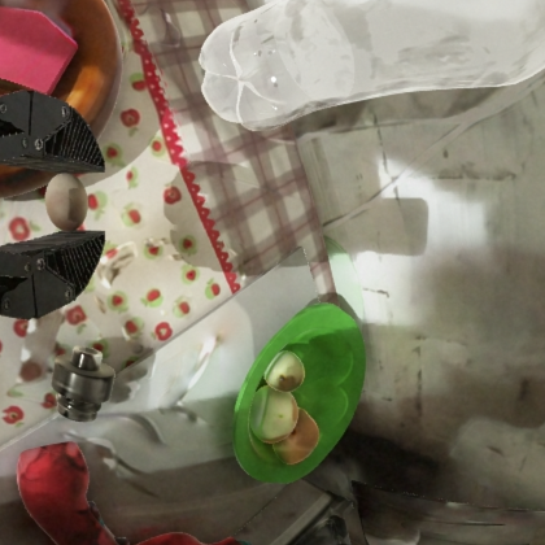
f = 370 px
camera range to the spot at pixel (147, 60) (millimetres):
255
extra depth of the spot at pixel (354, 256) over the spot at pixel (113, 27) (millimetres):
217
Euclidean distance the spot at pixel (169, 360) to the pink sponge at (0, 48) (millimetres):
270
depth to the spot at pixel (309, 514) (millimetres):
457
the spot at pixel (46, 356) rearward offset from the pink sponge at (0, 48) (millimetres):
84
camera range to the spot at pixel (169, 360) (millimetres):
301
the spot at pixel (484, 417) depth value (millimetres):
409
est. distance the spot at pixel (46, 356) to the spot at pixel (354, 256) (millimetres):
325
